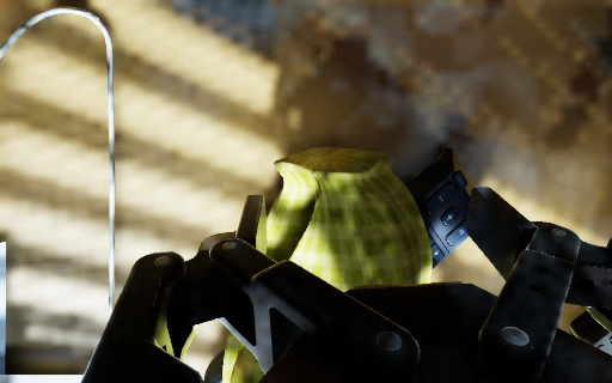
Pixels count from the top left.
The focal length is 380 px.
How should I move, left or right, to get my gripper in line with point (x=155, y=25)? left
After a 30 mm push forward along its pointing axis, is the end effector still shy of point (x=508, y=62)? yes
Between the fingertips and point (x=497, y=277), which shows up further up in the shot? the fingertips
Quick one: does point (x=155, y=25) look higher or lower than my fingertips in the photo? higher
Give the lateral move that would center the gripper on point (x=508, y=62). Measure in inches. right by 3.2 in
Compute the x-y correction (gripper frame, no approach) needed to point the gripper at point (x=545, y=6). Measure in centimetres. right by 9.6 cm, up by 7.9 cm
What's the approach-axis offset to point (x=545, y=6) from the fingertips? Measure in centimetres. 5.3 cm
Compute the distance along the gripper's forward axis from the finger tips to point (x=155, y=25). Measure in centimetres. 0.6 cm
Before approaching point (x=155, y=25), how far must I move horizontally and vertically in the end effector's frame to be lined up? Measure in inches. left by 3.2 in, up by 2.8 in
